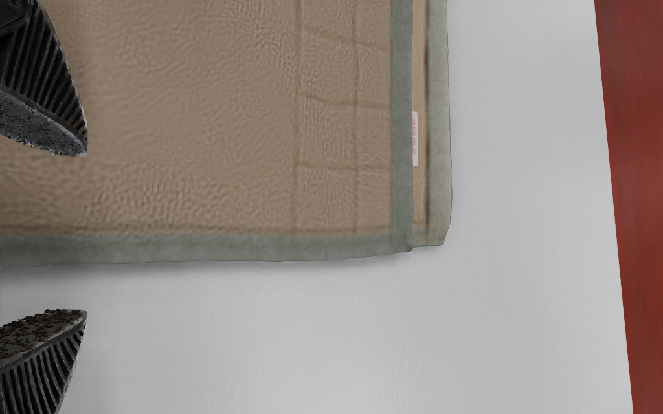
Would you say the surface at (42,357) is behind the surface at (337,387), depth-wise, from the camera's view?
no
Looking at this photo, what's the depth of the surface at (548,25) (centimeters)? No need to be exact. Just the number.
43
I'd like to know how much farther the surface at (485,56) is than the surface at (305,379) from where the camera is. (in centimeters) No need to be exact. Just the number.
9
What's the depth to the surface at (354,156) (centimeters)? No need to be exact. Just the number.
31
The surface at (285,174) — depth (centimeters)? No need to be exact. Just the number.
28
